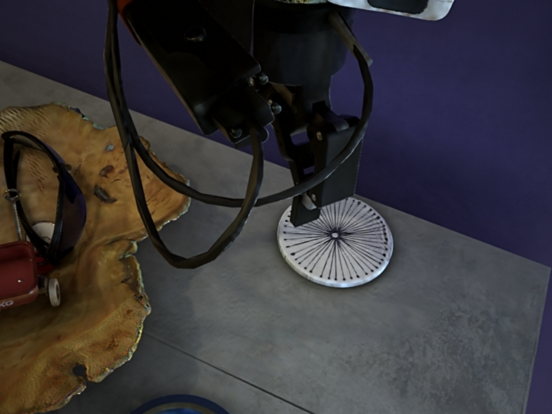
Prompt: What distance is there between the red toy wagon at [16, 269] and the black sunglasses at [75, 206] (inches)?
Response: I get 2.8 inches.

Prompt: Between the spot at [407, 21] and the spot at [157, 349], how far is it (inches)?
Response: Approximately 12.7 inches.

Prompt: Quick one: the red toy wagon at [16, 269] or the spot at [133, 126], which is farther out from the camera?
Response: Probably the red toy wagon at [16, 269].

